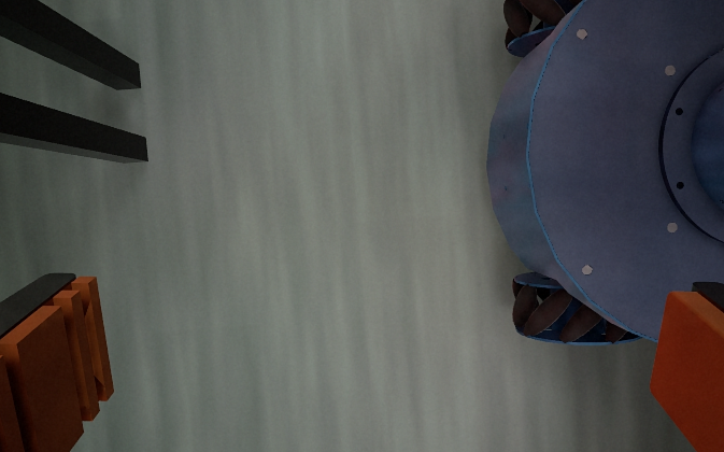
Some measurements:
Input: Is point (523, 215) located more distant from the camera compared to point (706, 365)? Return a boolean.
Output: true
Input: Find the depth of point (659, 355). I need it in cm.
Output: 7 cm or so.
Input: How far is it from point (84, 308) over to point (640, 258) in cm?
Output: 73 cm
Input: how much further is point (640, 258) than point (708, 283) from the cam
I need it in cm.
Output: About 62 cm further away.
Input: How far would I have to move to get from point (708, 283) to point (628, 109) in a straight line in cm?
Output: It comes to 69 cm.
